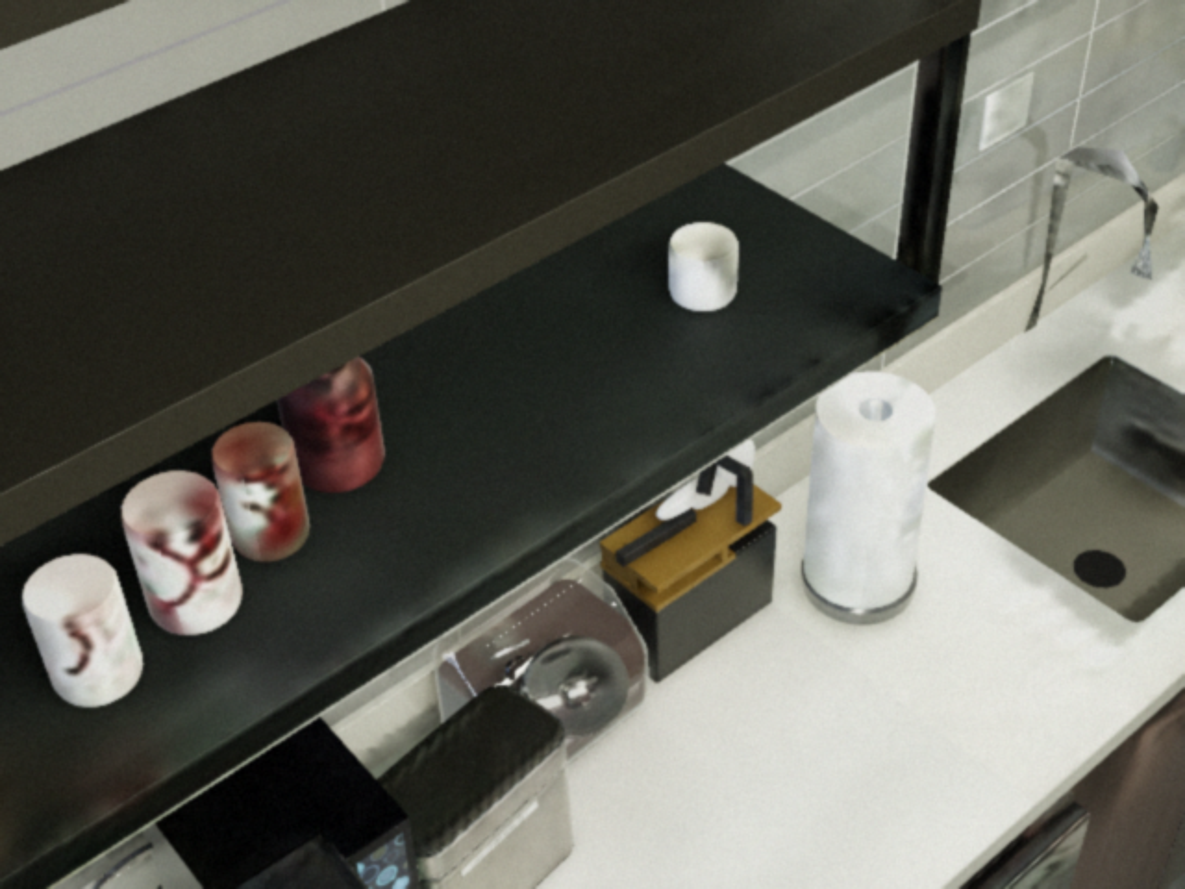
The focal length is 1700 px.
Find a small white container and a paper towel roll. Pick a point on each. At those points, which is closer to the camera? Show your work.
Small white container: at (708, 249), depth ≈ 175.2 cm
Paper towel roll: at (882, 460), depth ≈ 210.6 cm
Comparison: 175.2 < 210.6
Answer: small white container
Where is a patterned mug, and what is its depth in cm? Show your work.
Position in the image: (95, 656)
Opposite edges: (59, 557), (107, 703)
Apparent size = √((107 - 59)² + (703 - 557)²) = 154 px
Actual size ≈ 12.8 cm
Depth = focal length · actual size / apparent size = 1700 · 12.8 / 154 = 141.3 cm
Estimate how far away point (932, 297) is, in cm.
179.8
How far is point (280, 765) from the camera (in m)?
1.757
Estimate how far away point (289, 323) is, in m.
1.229
